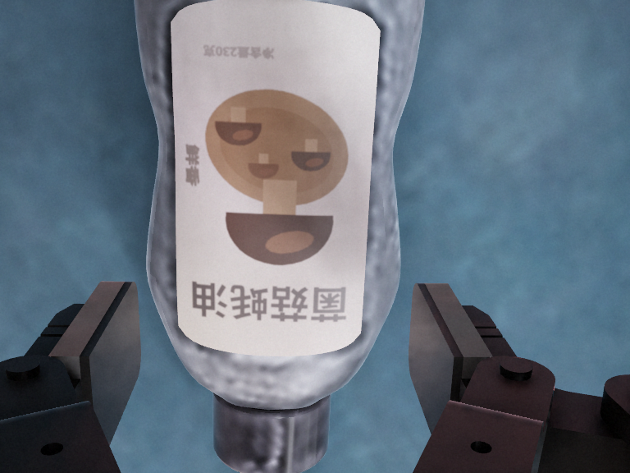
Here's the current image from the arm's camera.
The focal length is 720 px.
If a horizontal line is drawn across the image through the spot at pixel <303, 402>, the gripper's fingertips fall above it.
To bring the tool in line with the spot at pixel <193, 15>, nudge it left.
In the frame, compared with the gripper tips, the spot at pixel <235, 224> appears higher.
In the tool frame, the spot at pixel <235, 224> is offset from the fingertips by 1.0 cm to the left, 1.6 cm up and 2.5 cm forward.
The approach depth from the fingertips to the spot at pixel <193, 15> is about 2.6 cm.
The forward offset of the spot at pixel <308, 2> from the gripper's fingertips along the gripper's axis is 2.4 cm.
